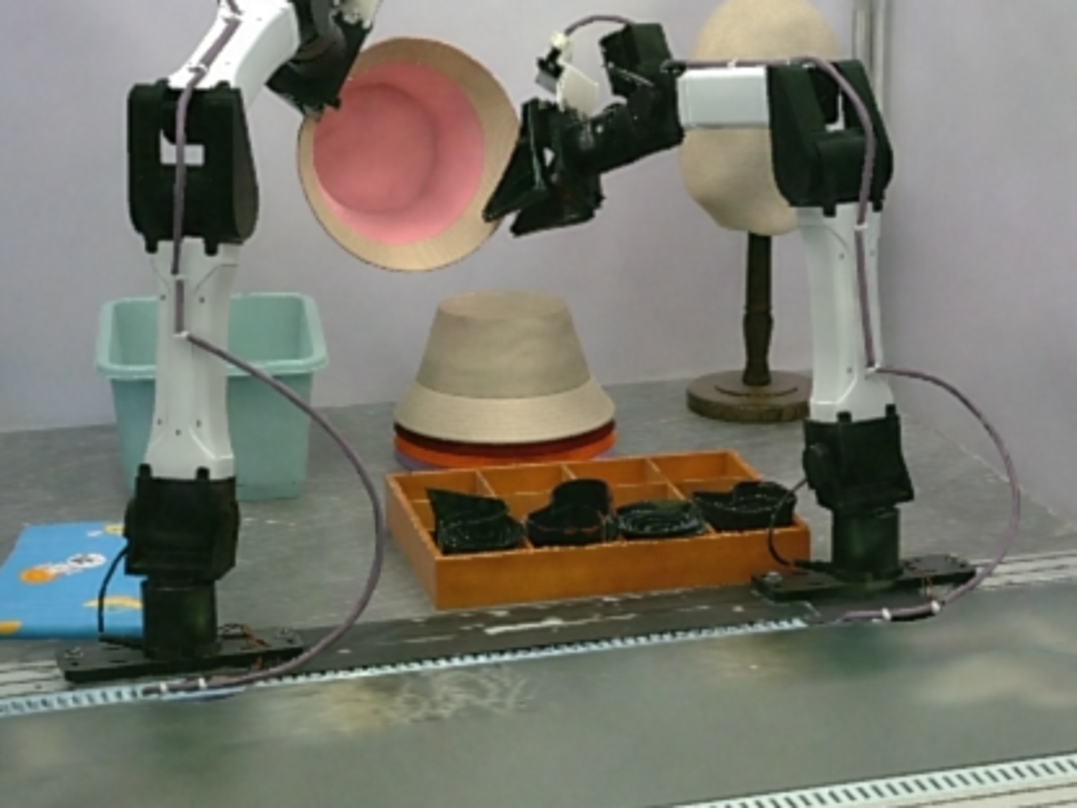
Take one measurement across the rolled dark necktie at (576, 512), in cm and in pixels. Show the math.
Physical size: about 8.5 cm
Opposite edges: (523, 516), (615, 510)
Size in pixels = sqrt((615 - 523)^2 + (516 - 510)^2) = 92 px
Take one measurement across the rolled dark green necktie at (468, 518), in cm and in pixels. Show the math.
Physical size: about 7.0 cm
Opposite edges: (435, 522), (512, 515)
Size in pixels = sqrt((512 - 435)^2 + (522 - 515)^2) = 77 px
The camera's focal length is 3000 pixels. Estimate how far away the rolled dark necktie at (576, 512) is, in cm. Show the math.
Distance = focal length * physical size / size in pixels = 3000 * 8.5 / 92 = 277.2 cm
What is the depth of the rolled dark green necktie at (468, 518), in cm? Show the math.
Distance = focal length * physical size / size in pixels = 3000 * 7.0 / 77 = 272.7 cm
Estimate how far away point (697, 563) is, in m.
2.757
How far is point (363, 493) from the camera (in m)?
3.019
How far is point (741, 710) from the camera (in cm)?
245.8
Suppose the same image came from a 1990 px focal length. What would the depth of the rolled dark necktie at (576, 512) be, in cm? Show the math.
Distance = focal length * physical size / size in pixels = 1990 * 8.5 / 92 = 183.9 cm
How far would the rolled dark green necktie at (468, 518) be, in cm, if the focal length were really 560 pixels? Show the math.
Distance = focal length * physical size / size in pixels = 560 * 7.0 / 77 = 50.9 cm
